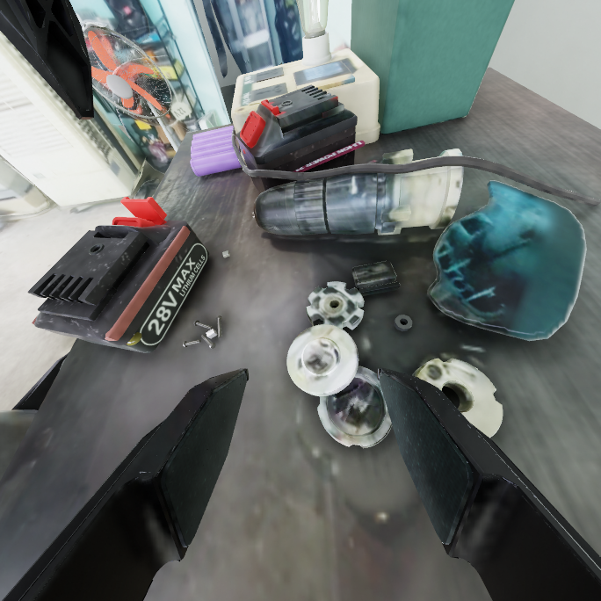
i need the depth for point (244, 412)

0.124 m

Depth reading at point (499, 172)?

0.127 m

how far away is the teal plastic housing at (480, 278) from the camera in this shot

0.123 m

how far away is the off-white round disc at (319, 354) from the camera in this shot

0.125 m

